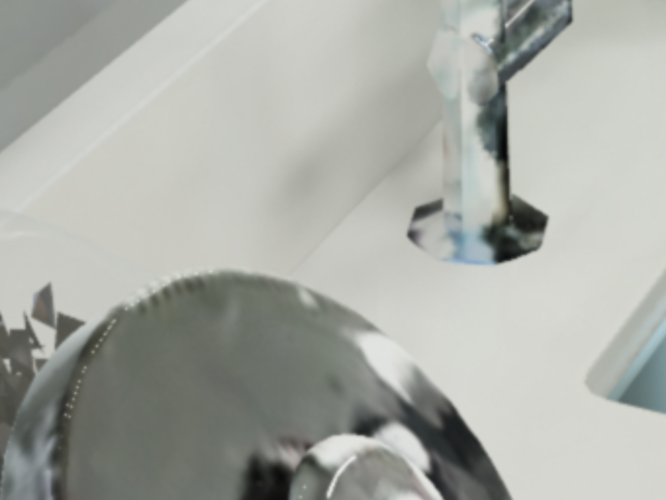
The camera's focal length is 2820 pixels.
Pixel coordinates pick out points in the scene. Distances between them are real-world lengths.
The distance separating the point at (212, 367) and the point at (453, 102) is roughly 40 centimeters.
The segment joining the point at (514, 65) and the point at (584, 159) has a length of 9 centimeters.
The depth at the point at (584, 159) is 98 centimeters.
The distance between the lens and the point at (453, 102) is 91 centimeters.
